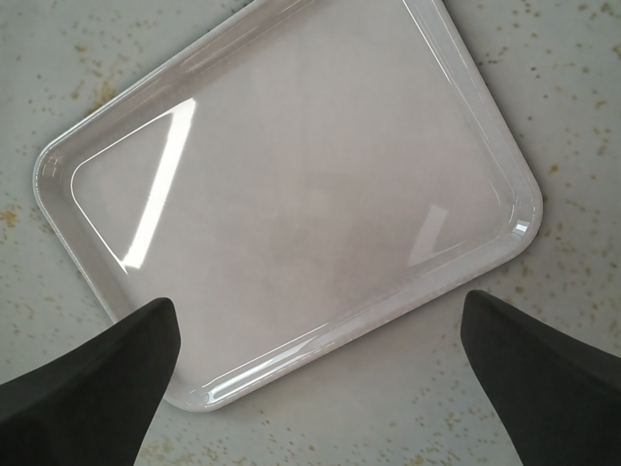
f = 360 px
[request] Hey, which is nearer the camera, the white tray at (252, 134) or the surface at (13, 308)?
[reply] the white tray at (252, 134)
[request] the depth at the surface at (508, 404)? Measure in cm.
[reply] approx. 9.7 centimetres
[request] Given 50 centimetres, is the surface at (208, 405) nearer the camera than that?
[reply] yep
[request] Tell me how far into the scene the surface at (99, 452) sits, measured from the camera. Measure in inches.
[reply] approx. 3.1 inches
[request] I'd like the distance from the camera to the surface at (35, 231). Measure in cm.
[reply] approx. 24.0 centimetres
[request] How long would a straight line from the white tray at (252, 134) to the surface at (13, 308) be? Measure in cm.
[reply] approx. 20.5 centimetres
